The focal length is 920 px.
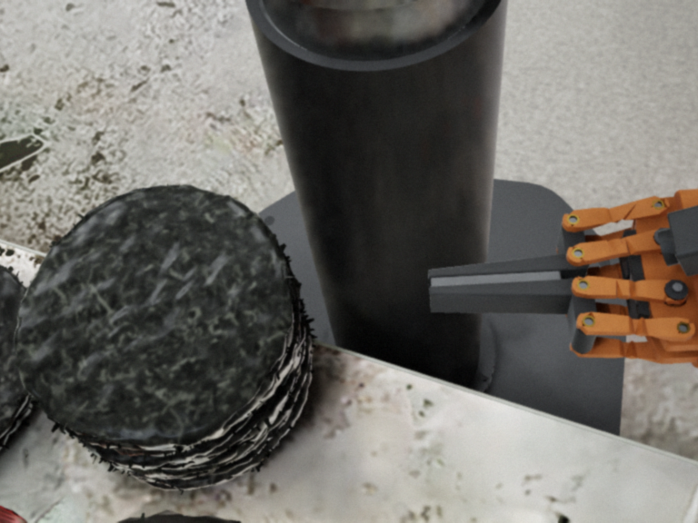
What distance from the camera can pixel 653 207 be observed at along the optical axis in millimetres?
457

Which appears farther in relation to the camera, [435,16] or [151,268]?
[151,268]

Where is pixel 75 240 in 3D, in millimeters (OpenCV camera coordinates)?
(-210, -16, 698)

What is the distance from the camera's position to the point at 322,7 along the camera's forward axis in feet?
1.503

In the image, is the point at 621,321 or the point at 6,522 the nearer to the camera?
the point at 621,321

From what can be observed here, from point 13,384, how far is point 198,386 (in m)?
0.210

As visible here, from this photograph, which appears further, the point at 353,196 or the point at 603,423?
the point at 603,423

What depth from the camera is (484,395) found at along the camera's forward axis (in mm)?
738

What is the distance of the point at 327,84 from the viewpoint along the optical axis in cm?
51.9

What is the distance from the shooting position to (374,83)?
510 millimetres

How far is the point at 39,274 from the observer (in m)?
0.687

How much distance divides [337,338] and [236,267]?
256 mm

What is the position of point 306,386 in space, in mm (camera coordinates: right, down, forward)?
(-34, 100, 734)

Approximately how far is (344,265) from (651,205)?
30.5 centimetres

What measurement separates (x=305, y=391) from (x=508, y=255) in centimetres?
44.1

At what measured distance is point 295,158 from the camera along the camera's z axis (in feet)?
2.059

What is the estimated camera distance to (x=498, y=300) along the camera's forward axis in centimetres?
45.2
